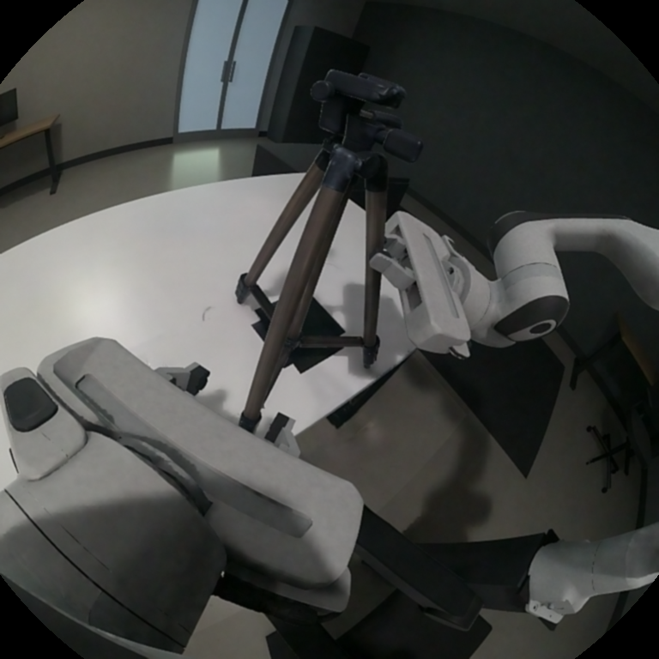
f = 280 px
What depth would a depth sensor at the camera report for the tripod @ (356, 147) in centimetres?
Estimated at 18.8 cm.

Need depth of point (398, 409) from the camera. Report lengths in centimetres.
133.5 cm.

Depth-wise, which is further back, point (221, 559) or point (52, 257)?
The more distant is point (52, 257).

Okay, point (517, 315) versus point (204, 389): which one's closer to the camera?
That would be point (517, 315).

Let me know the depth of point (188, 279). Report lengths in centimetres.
51.4 cm or so.

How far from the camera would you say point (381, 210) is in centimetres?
24.3 cm.

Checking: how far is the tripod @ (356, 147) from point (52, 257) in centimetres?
About 72.6 cm apart.

